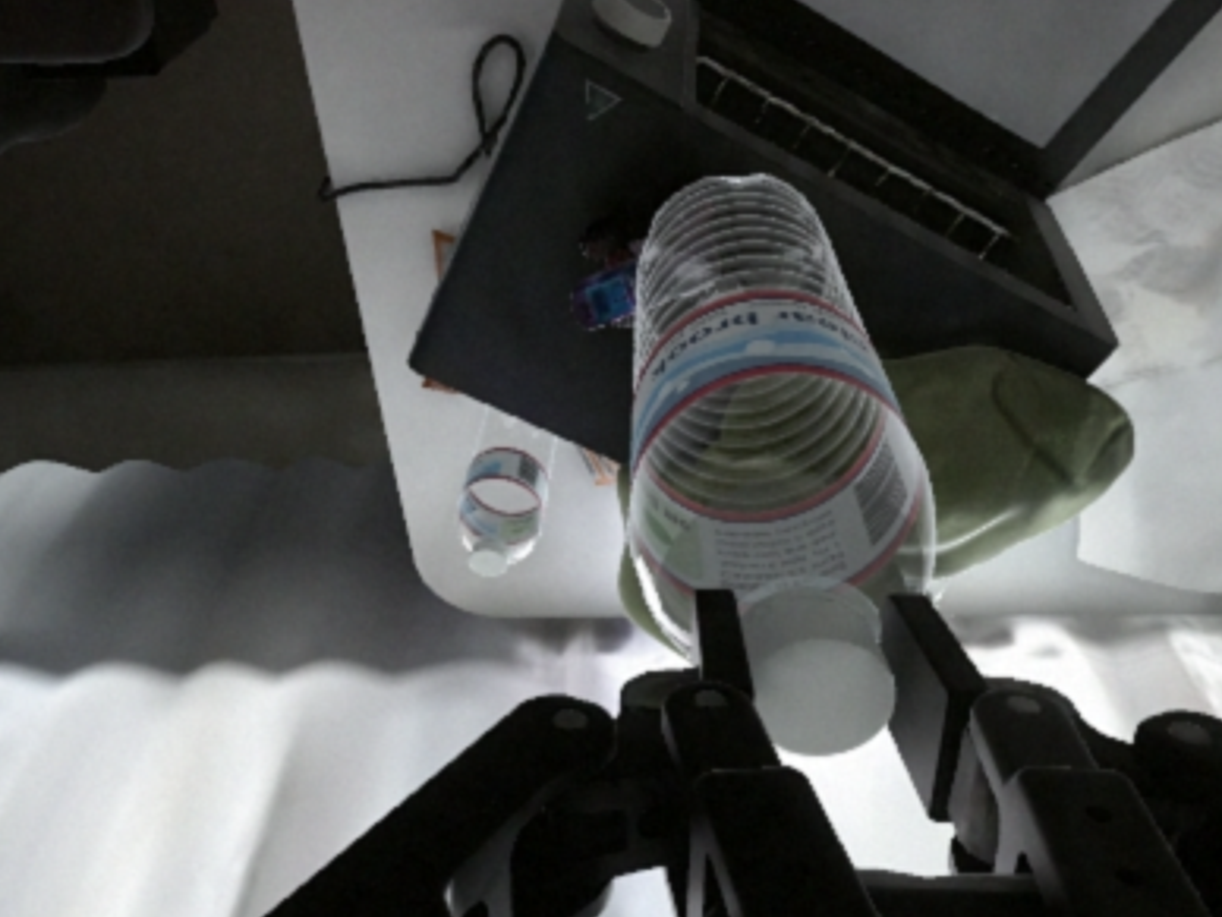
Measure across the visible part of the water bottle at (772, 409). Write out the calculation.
Actual span ~ 5.6 cm
Edges: (633, 421), (894, 399)
Apparent span = sqrt((894 - 633)**2 + (421 - 399)**2) = 262 px
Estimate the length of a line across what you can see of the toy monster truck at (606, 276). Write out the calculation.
Actual span ~ 5.9 cm
Edges: (600, 327), (614, 214)
Apparent span = sqrt((614 - 600)**2 + (327 - 214)**2) = 114 px
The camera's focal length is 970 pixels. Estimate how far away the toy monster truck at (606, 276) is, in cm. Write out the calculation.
Distance = focal length * actual span / apparent span = 970 * 5.9 / 114 = 50.2 cm
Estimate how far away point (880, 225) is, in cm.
50.5
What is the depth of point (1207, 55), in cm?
63.7
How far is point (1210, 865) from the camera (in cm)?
12.6
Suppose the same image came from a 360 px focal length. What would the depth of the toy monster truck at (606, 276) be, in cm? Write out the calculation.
Distance = focal length * actual span / apparent span = 360 * 5.9 / 114 = 18.6 cm
